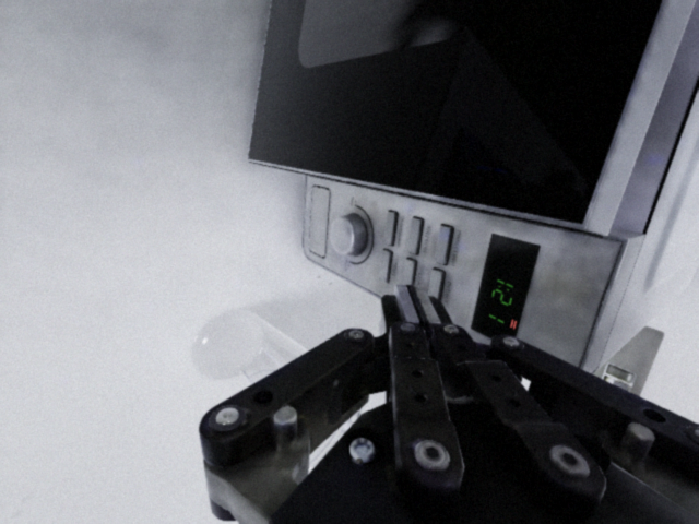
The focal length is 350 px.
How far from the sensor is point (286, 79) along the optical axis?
23.2cm

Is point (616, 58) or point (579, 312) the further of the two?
point (579, 312)

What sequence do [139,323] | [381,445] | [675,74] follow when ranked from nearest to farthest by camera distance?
1. [381,445]
2. [675,74]
3. [139,323]

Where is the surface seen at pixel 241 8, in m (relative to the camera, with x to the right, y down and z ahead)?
(-0.078, -0.185, 0.256)

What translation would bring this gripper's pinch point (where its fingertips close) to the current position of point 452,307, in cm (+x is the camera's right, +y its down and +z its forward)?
(3.5, 0.7, 4.0)

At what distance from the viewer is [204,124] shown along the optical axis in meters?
0.263

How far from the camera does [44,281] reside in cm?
23.0

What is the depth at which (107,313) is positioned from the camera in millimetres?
259

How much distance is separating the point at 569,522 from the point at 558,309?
0.381 ft

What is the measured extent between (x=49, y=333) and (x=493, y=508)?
0.290 metres

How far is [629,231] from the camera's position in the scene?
0.153 meters

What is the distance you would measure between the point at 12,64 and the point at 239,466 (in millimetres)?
252

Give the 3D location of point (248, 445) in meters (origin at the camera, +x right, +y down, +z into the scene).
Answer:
(-0.023, 0.041, 0.078)

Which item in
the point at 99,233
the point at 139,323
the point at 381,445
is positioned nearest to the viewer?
the point at 381,445

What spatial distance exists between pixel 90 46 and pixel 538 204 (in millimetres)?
263

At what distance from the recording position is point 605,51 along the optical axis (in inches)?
3.90

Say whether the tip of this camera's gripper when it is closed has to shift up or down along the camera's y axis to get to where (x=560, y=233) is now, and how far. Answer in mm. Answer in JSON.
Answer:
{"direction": "up", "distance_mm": 32}

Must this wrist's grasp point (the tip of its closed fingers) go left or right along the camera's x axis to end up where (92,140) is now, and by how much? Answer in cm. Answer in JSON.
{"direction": "left", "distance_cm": 19.1}

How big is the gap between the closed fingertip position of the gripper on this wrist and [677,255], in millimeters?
185

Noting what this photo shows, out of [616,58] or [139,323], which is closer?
[616,58]

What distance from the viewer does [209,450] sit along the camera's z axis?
75 millimetres

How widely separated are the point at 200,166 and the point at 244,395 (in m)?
0.229

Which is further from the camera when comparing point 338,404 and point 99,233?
point 99,233

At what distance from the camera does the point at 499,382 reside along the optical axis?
8.9 cm

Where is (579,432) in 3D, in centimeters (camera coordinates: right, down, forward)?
(6.4, 4.8, 9.8)

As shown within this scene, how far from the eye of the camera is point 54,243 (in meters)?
0.227

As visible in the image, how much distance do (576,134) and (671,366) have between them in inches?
16.35
